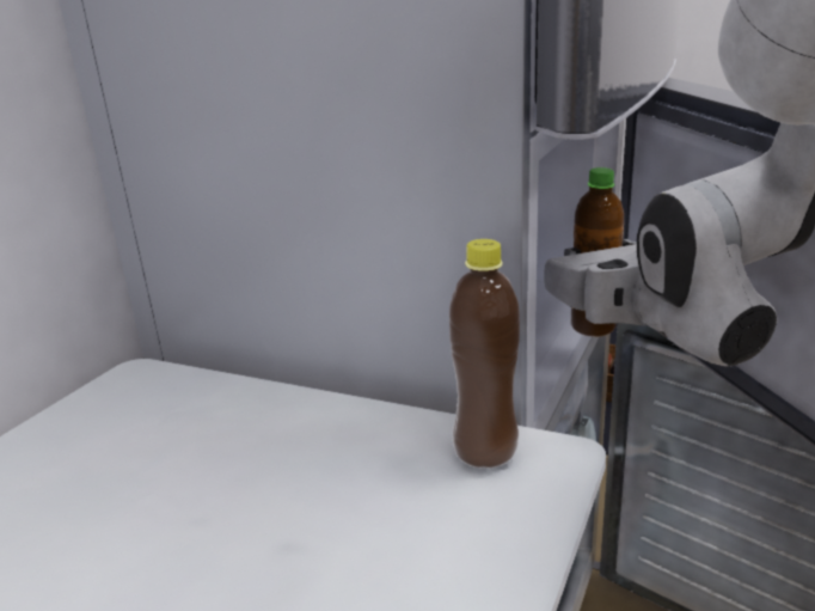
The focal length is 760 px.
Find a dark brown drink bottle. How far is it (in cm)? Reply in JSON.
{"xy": [494, 310], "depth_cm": 66.2}
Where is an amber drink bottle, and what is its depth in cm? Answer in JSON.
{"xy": [589, 236], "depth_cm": 93.7}
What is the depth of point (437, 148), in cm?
73.3
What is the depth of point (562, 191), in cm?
121.7
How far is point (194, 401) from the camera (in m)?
0.849
